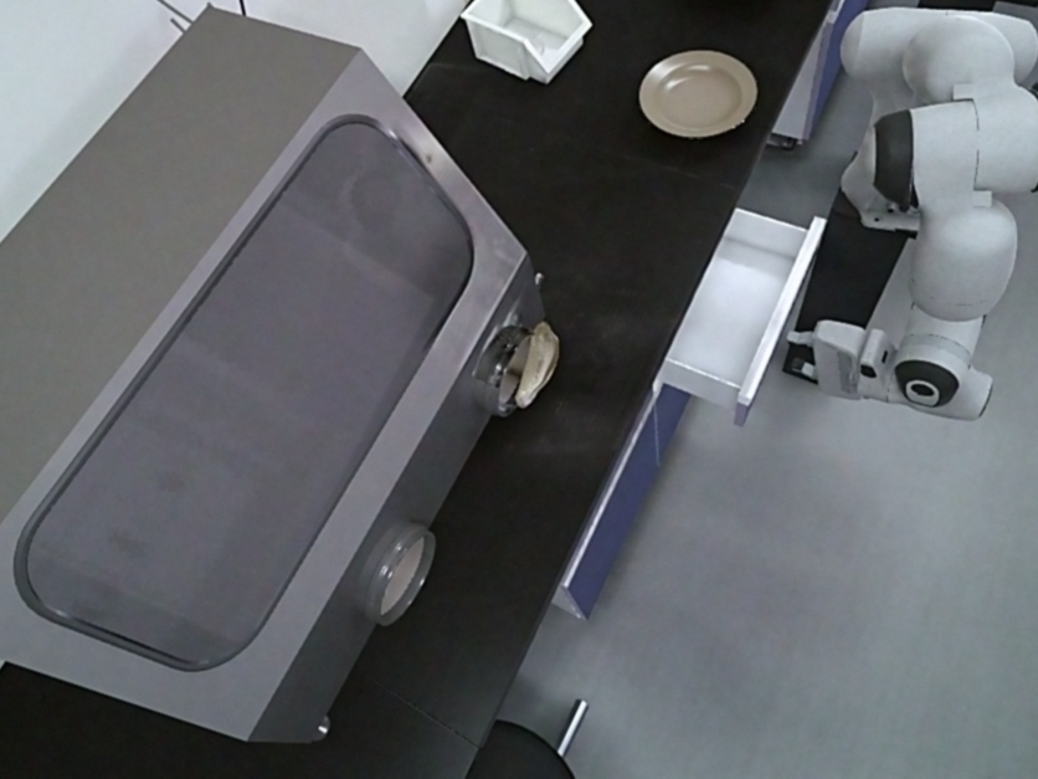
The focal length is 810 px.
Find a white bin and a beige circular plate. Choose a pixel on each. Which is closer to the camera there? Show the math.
White bin: pixel (535, 15), depth ≈ 179.7 cm
Beige circular plate: pixel (730, 93), depth ≈ 158.8 cm
Depths: 158.8 < 179.7
Closer to the camera: beige circular plate
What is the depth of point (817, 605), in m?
1.84
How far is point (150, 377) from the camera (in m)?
0.86
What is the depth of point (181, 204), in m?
0.93
